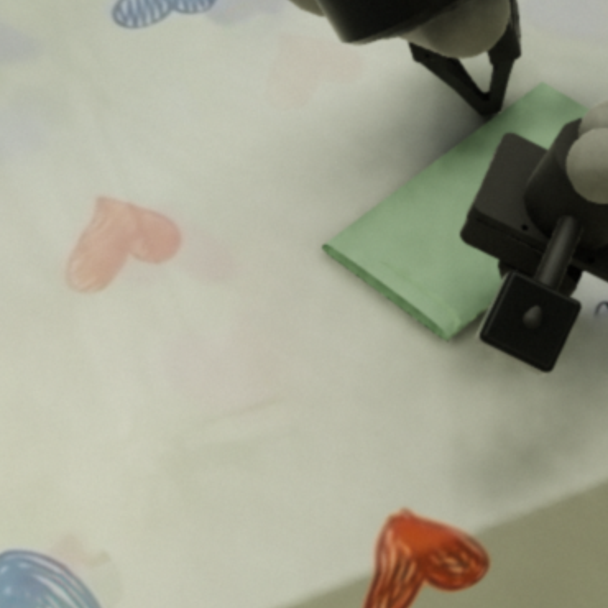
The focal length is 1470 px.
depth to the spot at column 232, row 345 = 35.1 in.
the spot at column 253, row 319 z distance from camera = 35.6 in.
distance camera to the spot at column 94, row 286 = 36.5 in.
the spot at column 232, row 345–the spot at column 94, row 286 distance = 4.0 in.
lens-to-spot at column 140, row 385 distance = 34.4 in.
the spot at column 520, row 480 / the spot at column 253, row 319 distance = 7.6 in.
